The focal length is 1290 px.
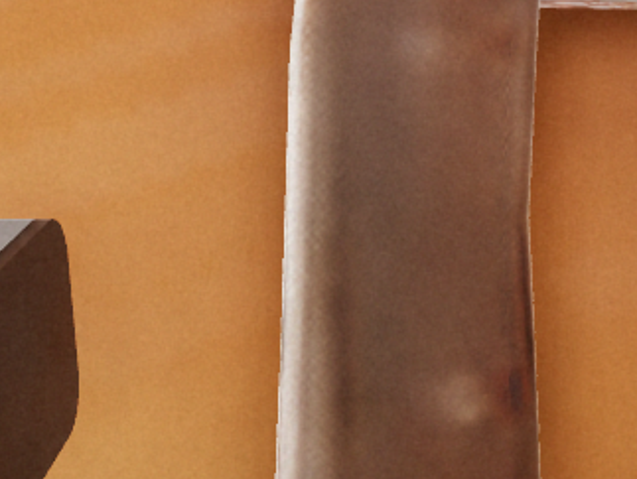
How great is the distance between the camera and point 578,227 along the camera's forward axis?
0.590ft

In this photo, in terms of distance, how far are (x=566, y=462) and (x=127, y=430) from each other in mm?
61

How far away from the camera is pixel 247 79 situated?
18.8cm

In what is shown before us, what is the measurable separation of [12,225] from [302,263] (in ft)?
0.157

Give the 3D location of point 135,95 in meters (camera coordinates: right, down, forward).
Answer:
(-0.026, -0.021, 0.189)

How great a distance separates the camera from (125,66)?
190 mm

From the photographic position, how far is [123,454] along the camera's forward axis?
180mm

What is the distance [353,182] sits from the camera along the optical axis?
162 millimetres

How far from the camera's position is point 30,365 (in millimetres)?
116

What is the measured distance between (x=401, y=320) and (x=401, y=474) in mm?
19

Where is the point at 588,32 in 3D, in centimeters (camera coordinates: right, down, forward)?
(3.9, -3.0, 18.5)

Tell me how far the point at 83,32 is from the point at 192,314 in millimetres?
45

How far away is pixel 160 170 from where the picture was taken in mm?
187

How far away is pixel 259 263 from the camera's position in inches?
7.21

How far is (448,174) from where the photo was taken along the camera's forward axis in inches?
6.35

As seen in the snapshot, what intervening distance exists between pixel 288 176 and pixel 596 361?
0.165ft

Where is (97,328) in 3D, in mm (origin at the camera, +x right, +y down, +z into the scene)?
(-31, 12, 184)
